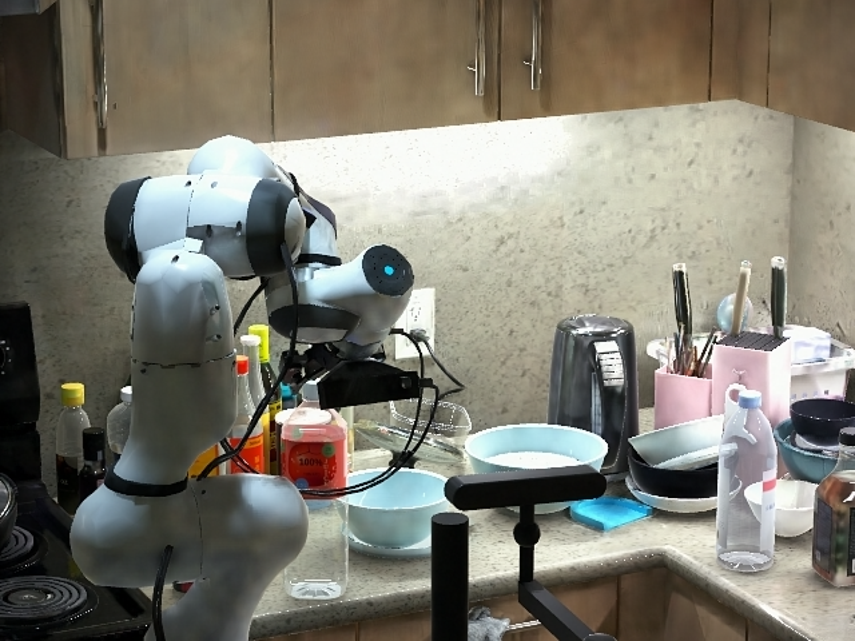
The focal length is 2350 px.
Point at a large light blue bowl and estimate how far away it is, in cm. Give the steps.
Pixel: (593, 445)
Opposite edges: (465, 450), (607, 446)
Size in the image = √((607 − 465)² + (450 − 446)²) = 142 px
True size ≈ 21.8 cm
Distance from the camera = focal length × true size ÷ size in the image = 2350 × 21.8 ÷ 142 = 360.8 cm
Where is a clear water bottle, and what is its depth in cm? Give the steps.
Pixel: (755, 448)
Opposite edges: (744, 571), (749, 408)
Size in the image = √((749 − 744)² + (571 − 408)²) = 163 px
True size ≈ 23.4 cm
Distance from the camera = focal length × true size ÷ size in the image = 2350 × 23.4 ÷ 163 = 337.4 cm
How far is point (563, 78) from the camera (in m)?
3.546
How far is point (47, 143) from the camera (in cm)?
330.1
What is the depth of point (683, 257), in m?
4.063
